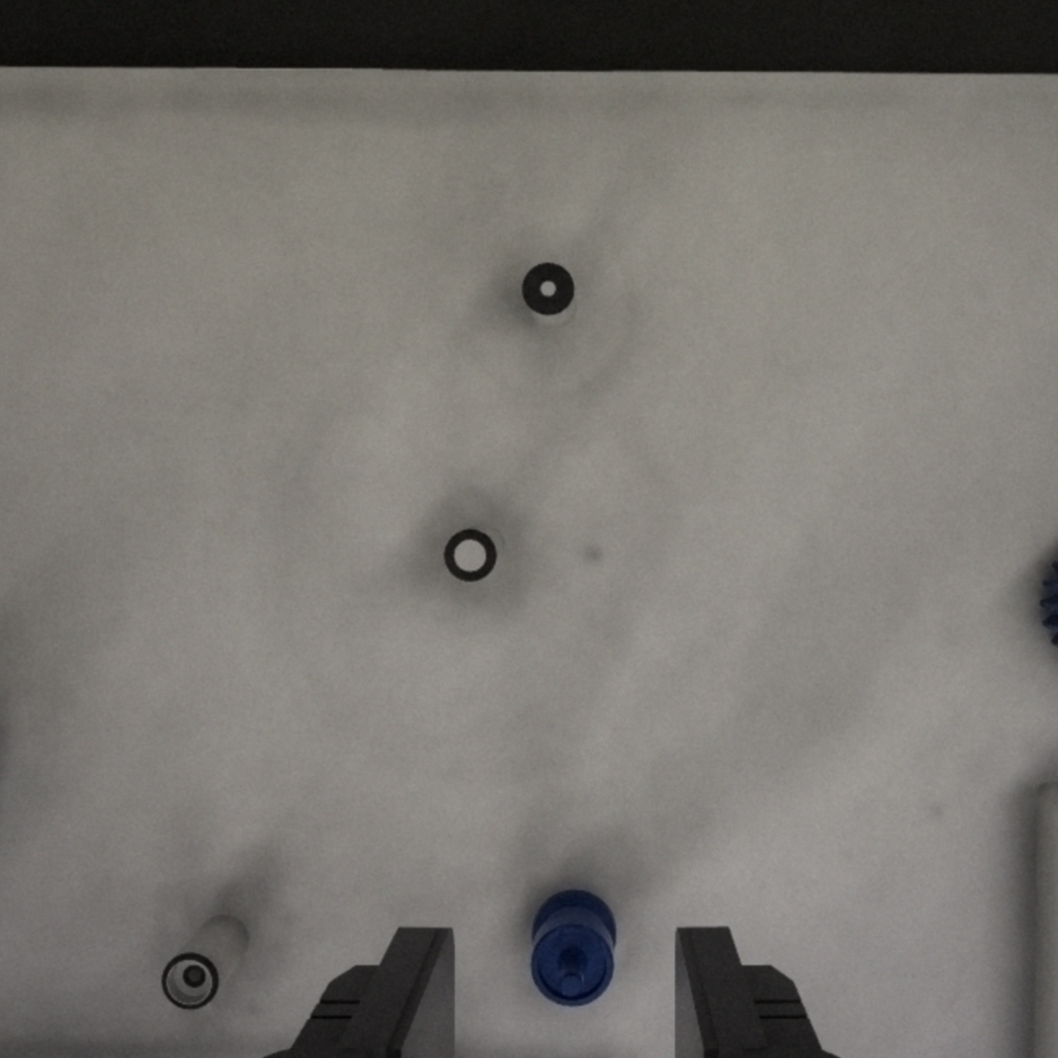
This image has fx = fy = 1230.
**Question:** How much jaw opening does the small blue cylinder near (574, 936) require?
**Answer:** The real-world width of the small blue cylinder near (574, 936) is close to 12 millimeters.

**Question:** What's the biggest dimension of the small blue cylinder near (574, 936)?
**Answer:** End to end, the small blue cylinder near (574, 936) spans about 18 millimeters.

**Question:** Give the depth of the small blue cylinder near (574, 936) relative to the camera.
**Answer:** The small blue cylinder near (574, 936) is at a depth of 184 millimeters.

